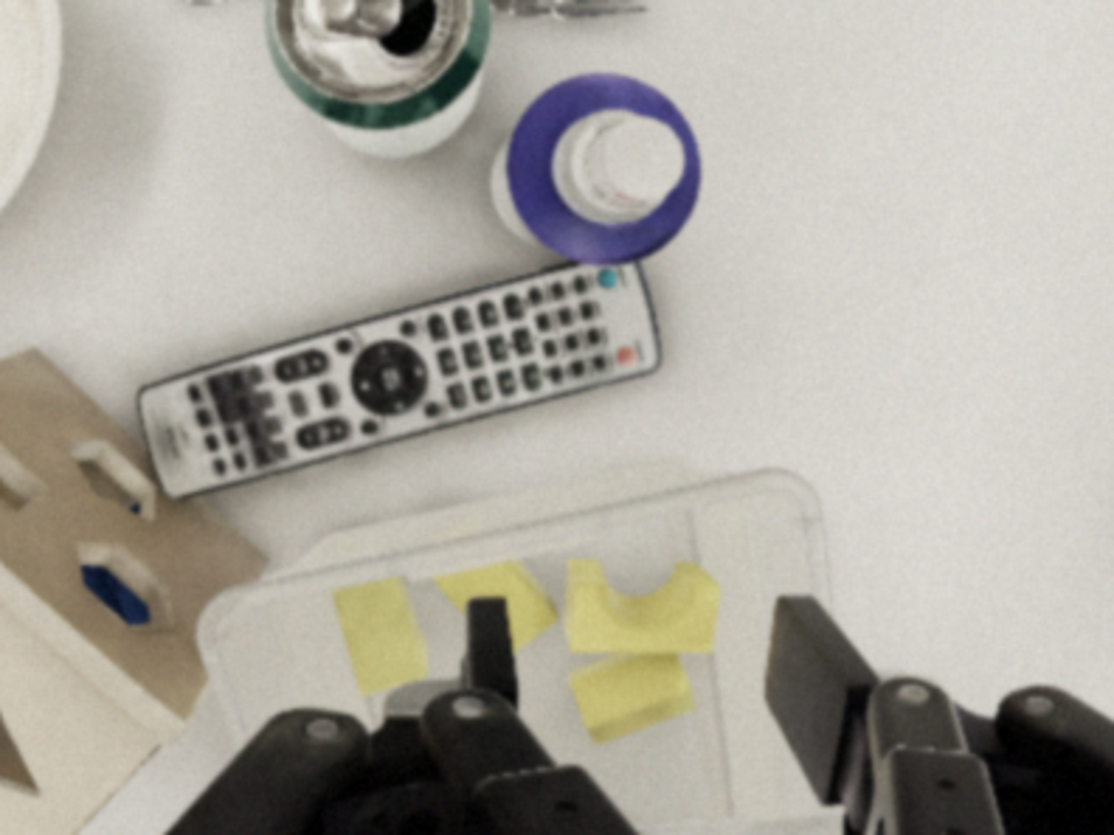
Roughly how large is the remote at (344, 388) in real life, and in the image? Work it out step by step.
Physical size ≈ 20.5 cm
Opposite edges: (146, 442), (652, 305)
Size in pixels = √((652 - 146)² + (442 - 305)²) = 524 px
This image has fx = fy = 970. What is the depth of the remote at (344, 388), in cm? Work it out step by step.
Distance from the camera = focal length · physical size / size in pixels = 970 · 20.5 / 524 = 37.9 cm
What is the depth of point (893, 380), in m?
0.39
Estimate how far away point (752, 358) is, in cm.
38.5
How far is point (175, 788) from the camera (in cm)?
44.5
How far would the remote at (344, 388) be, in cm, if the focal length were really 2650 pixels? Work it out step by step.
Distance from the camera = focal length · physical size / size in pixels = 2650 · 20.5 / 524 = 103.7 cm
